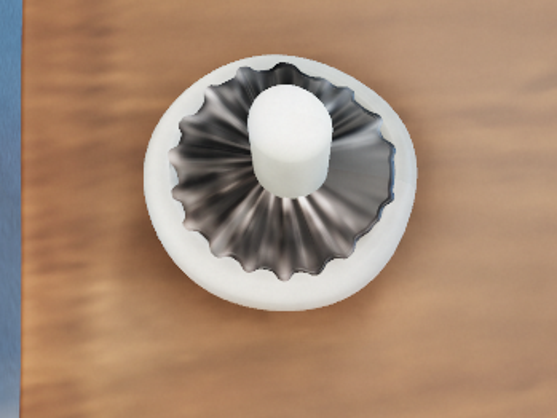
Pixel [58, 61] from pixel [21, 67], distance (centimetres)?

0.7 cm.

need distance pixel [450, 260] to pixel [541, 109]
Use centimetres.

3.6 cm.

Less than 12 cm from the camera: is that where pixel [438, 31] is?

No.

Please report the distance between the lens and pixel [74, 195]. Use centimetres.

27.9 cm.

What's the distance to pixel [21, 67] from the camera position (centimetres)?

29.1 cm.

